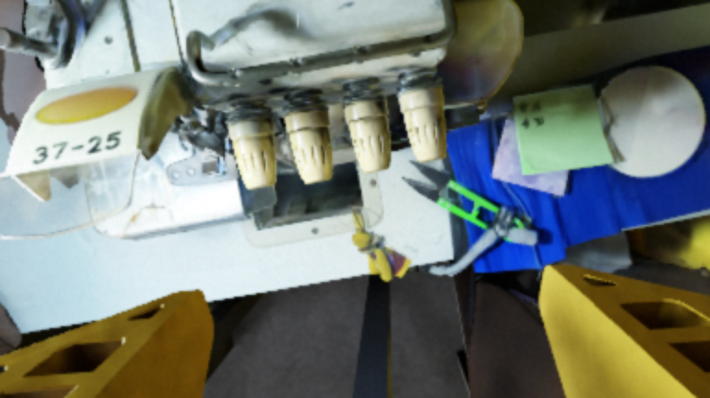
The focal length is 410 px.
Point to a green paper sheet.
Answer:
(570, 128)

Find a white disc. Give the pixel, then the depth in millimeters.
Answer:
[657,100], 337 millimeters

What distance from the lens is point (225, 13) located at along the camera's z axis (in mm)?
177

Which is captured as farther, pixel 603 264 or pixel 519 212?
pixel 603 264

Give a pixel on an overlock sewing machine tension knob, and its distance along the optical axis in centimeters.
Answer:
(253, 139), 19.8 centimeters

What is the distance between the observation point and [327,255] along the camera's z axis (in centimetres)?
39.2

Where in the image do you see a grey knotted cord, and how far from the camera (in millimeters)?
(454, 268), 374 millimeters

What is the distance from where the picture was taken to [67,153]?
160 millimetres

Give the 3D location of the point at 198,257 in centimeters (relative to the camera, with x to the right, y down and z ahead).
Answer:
(-14.5, 5.2, 40.3)

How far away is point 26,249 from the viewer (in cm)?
41.6

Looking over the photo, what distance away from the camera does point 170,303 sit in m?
0.09

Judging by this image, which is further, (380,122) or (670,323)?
(380,122)

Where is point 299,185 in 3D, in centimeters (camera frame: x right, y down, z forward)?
(-5.8, -1.8, 45.6)

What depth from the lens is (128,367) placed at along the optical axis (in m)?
0.07

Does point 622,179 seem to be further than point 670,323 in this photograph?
Yes

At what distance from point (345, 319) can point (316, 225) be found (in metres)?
0.85

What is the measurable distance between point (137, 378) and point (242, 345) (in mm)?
1230

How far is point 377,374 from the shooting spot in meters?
0.54

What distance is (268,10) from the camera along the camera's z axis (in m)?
0.17

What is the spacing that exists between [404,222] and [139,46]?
26.1 cm

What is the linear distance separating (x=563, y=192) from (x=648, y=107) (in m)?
0.10
